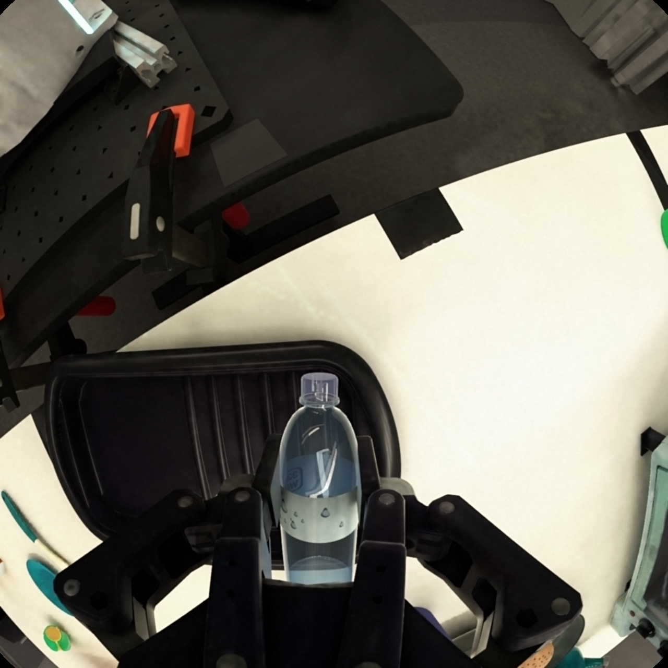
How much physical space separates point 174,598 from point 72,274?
0.975 feet

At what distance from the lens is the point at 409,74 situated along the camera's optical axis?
16.6 centimetres

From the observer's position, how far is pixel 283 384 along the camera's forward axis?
0.191 metres

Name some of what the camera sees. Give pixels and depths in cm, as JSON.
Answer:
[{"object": "water bottle", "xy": [307, 536], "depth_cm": 11.1}]

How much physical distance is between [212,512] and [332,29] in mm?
300

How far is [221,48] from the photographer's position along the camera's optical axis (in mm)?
161

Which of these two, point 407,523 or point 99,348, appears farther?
point 99,348

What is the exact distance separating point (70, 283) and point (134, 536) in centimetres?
19.1

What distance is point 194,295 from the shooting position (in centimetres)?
96.3

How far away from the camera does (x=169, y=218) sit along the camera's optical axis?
147 millimetres

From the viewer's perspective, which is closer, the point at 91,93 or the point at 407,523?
the point at 407,523

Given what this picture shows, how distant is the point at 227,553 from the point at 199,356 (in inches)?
4.69

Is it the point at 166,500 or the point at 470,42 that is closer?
the point at 166,500

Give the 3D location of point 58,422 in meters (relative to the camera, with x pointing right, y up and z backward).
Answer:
(-0.207, -0.067, -0.169)

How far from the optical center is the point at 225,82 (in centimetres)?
16.4

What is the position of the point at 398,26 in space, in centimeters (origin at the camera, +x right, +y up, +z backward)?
(5.1, 24.1, -16.3)

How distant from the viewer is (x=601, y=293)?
19.6 cm

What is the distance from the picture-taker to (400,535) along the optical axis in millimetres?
74
